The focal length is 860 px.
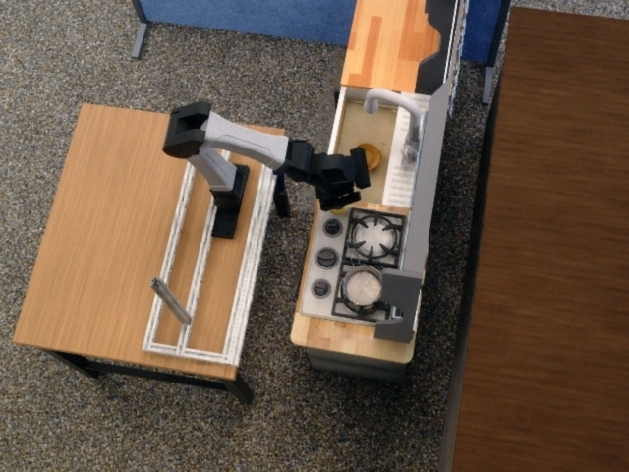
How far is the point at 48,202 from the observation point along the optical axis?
2.783m

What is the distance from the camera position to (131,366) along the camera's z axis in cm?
258.0

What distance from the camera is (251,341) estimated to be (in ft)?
8.473

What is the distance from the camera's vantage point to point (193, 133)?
5.712 ft

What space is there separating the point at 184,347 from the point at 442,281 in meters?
0.919

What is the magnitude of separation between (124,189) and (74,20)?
1100mm

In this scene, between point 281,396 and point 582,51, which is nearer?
point 582,51

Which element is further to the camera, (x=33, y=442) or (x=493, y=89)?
(x=493, y=89)

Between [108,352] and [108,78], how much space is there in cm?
121.6

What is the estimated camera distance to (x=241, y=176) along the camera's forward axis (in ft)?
6.714

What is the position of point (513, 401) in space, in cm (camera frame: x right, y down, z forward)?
(42.1, 35.0, 180.9)

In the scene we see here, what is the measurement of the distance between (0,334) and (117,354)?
770mm

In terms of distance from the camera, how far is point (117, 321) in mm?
2079

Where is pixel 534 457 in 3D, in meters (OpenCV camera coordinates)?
(0.454, 0.458, 1.768)

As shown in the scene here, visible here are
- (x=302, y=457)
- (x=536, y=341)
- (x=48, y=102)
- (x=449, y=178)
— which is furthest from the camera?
(x=48, y=102)

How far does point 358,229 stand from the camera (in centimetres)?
210.6

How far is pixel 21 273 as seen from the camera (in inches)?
106.44
